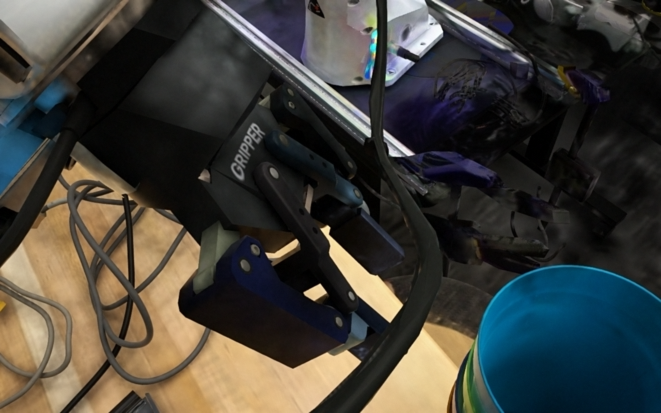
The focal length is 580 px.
**Question:** Now find how far the black cable at (129, 235) is from the light grey cable at (27, 387).
**Answer:** around 5.6 inches

**Question:** Estimate how far from the lens the black cable at (129, 235) is.
**Answer:** around 19.6 inches

**Question:** Can you tell me whether the point at (83, 180) or the tangled dark grey cable at (129, 288) is closer to the camera?
**Answer:** the tangled dark grey cable at (129, 288)

**Question:** What is the true 3D distance from the point at (114, 314) to the tangled dark grey cable at (129, 288)?
**Answer:** around 5.2 inches

**Question:** depth of the light grey cable at (27, 387)
**Answer:** around 18.0 inches

